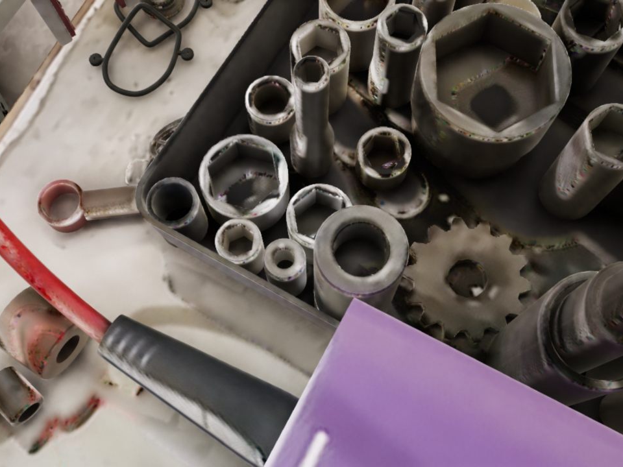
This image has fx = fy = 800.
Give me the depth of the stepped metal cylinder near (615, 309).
Roughly 207 millimeters from the viewpoint.
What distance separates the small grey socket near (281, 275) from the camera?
The camera is 292 millimeters from the small grey socket near (281, 275).
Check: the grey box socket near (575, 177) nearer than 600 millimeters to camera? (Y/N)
Y
